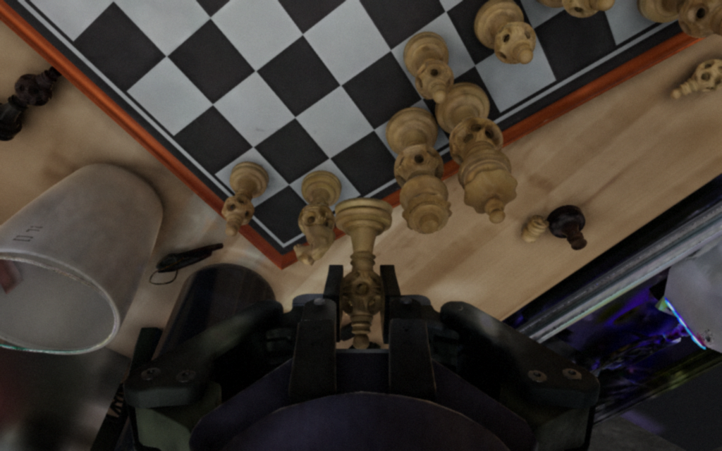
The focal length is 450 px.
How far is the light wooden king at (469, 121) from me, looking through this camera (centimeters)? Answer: Its depth is about 26.1cm.
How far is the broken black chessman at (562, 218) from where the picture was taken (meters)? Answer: I'd say 0.385m.
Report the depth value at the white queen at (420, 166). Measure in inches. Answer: I'd estimate 10.5in.
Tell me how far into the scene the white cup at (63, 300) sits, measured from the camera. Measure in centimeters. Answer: I'd estimate 34.5cm.
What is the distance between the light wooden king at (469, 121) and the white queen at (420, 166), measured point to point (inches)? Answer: Best guess: 1.5in.
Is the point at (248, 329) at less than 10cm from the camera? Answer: nope
